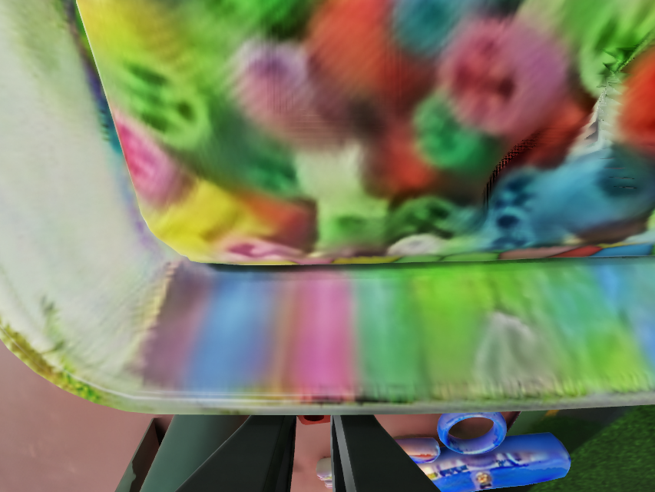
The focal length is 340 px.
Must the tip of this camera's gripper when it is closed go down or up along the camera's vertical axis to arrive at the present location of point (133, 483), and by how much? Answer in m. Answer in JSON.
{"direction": "down", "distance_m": 0.070}

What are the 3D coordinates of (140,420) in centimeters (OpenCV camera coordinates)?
(-9.7, 9.0, 17.6)

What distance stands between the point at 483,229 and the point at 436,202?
12 millimetres

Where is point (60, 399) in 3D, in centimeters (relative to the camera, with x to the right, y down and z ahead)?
(-13.3, 7.6, 16.9)

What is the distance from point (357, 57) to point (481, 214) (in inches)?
1.38

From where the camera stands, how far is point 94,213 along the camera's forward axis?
63mm

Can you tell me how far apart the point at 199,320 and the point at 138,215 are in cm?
2.7

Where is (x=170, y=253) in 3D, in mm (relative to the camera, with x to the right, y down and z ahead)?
(-37, 2, 81)

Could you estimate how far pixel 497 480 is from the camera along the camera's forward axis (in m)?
0.17

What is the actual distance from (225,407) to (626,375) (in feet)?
0.21

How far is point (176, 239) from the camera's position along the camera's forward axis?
0.231ft

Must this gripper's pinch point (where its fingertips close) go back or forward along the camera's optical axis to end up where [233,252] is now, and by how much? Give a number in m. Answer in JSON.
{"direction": "back", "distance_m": 0.037}

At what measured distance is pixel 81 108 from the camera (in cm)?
6.0

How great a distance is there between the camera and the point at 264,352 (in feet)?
0.21

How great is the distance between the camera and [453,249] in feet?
0.23

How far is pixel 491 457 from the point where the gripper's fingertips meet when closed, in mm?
125

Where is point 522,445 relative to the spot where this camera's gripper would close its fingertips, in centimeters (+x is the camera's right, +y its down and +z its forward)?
(10.2, 6.0, 6.5)

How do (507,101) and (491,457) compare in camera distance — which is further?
(491,457)

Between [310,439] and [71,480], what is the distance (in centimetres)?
14.8

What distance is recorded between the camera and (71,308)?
0.06 m

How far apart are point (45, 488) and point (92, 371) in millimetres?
234

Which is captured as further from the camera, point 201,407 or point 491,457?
point 491,457

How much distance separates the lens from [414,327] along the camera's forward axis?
6.7cm

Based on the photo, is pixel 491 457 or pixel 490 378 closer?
pixel 490 378

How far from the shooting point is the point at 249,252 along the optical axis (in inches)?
2.76
